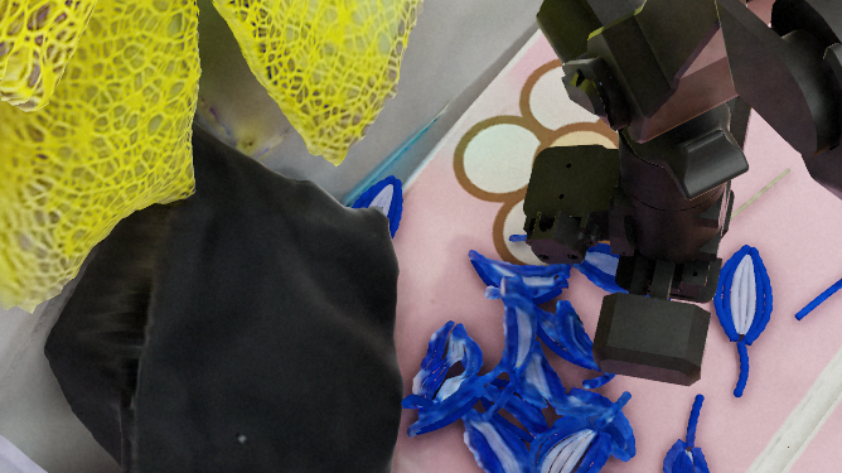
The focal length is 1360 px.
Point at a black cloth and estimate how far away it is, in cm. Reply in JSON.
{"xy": [192, 365], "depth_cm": 78.9}
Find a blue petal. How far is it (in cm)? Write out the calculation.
Position in the image: (513, 458)
Edges: (480, 467), (529, 458)
Size in the image = √((529 − 480)² + (467 − 458)²) = 50 px
Real size ≈ 3.3 cm
Depth = focal length × real size ÷ size in the image = 1360 × 3.3 ÷ 50 = 89.8 cm
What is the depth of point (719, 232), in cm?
76.7
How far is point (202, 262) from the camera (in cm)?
79.9
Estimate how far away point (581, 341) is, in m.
0.91
